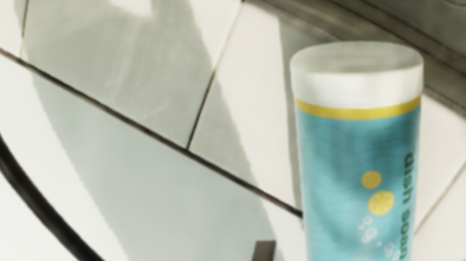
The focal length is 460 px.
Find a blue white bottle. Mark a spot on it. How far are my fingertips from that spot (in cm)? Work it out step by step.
Where the fingertips would meet: pixel (388, 248), depth ≈ 17.1 cm
Blue white bottle: pixel (344, 148), depth ≈ 19.5 cm
Ahead = object depth - fingertip depth = 19.5 - 17.1 = 2.4 cm
Right of the fingertips ≈ -1.4 cm
Down from the fingertips ≈ -4.1 cm
Distance = √(ahead² + right² + down²) = √(2.4² + (-1.4)² + (-4.1)²) = 5.0 cm
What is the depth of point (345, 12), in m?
0.295
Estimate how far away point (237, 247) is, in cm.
32.4
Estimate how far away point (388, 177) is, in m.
0.202
